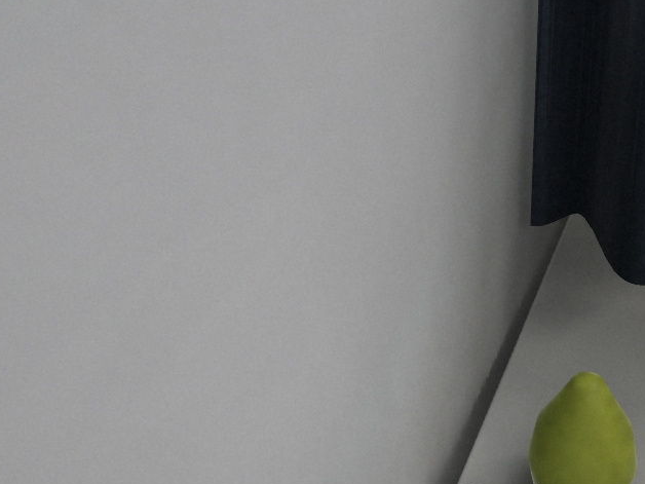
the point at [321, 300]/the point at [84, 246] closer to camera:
the point at [84, 246]
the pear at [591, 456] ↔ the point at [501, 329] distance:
9.9 cm
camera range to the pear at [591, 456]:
23.8 cm
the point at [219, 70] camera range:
13.3 cm
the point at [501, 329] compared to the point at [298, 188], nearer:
the point at [298, 188]
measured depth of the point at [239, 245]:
14.7 cm
